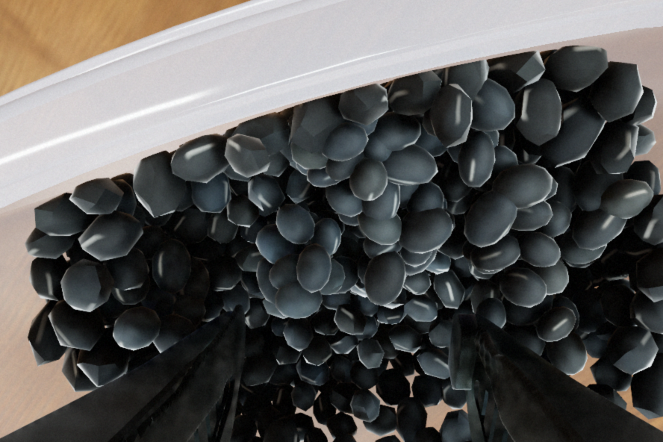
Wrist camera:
### Would the tool's pointing direction hit within 5 cm of the surface at <260, 312>? (yes/no)
Yes

### how much the gripper must go left-right, up-down and front-back for touching the surface at <427, 278> in cm? A rough figure will do. Reply in plain English.
The gripper-frame move from the fingertips to the surface at <427, 278> is 2 cm to the right, 0 cm up and 2 cm forward.

### Would moving the gripper 3 cm in its pointing direction leave it still before the surface at <260, 312>? (yes/no)
No

